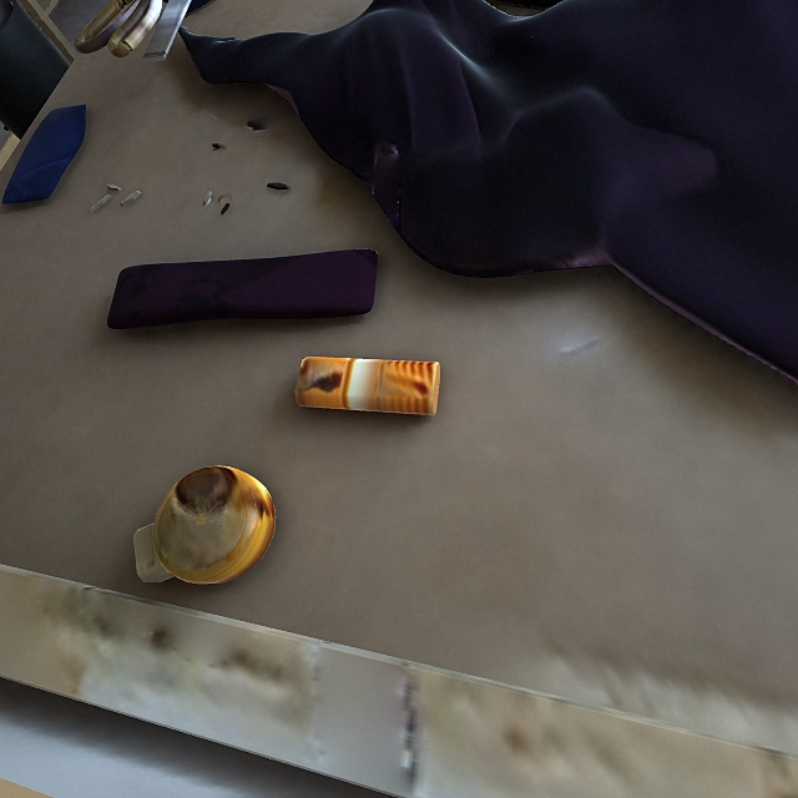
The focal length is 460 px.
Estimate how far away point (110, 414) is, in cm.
36.3
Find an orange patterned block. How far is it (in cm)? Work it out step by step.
Position in the image: (394, 382)
Edges: (296, 382), (438, 388)
Size in the image = √((438 − 296)² + (388 − 382)²) = 142 px
True size ≈ 10.0 cm
Depth = focal length × true size / size in the image = 460 × 10.0 / 142 = 32.4 cm
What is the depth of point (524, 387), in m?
0.314
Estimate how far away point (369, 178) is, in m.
0.383
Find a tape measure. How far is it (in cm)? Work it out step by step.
Position in the image: (195, 533)
Edges: (151, 524), (275, 524)
Size in the image = 275 − 151 = 124 px
True size ≈ 7.6 cm
Depth = focal length × true size / size in the image = 460 × 7.6 / 124 = 28.2 cm
